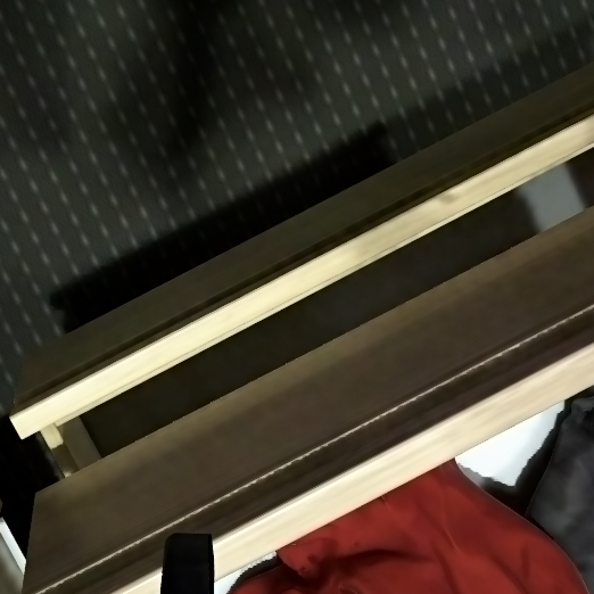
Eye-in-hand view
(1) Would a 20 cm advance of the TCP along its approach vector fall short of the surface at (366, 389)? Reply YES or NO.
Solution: YES
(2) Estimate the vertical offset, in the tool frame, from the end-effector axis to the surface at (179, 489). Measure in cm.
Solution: down: 13.3 cm
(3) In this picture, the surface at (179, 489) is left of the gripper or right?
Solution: left
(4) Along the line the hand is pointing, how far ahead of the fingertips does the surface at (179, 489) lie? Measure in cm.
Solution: 38.9 cm
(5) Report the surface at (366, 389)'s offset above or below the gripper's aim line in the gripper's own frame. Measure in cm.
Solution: down: 8.0 cm
